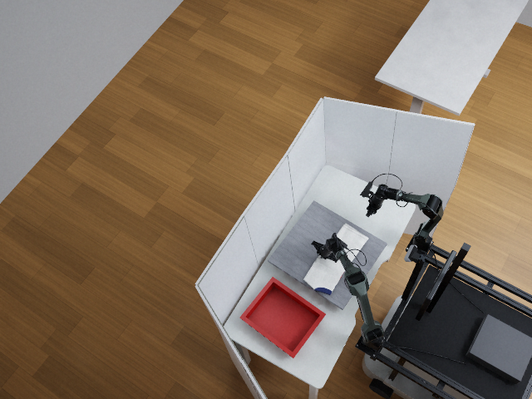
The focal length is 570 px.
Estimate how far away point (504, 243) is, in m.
3.924
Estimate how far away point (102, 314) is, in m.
3.836
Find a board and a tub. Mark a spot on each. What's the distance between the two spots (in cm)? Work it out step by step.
Board: pixel (293, 248), depth ≈ 310.5 cm
Tub: pixel (268, 317), depth ≈ 299.6 cm
Offset across the image ≈ 38.1 cm
Depth offset = 310.5 - 299.6 = 10.9 cm
Straight-line distance = sqrt(offset across the image^2 + depth offset^2) = sqrt(38.1^2 + 10.9^2) = 39.6 cm
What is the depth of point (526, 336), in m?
2.785
